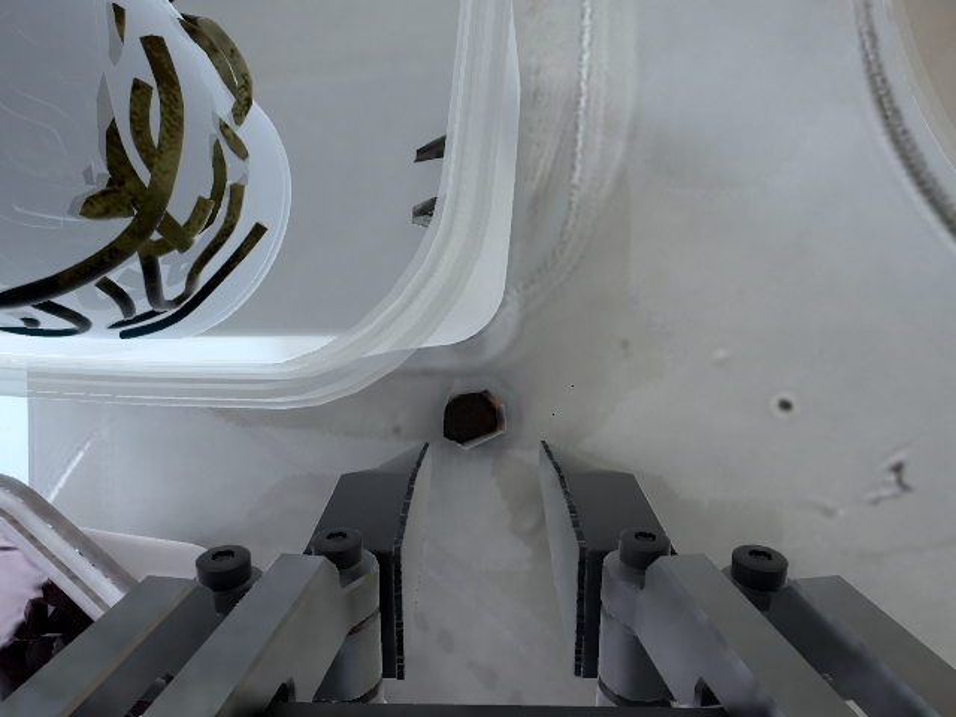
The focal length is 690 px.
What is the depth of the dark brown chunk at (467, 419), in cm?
17.0
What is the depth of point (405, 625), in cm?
9.8
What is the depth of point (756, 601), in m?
0.078
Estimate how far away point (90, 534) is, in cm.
15.3
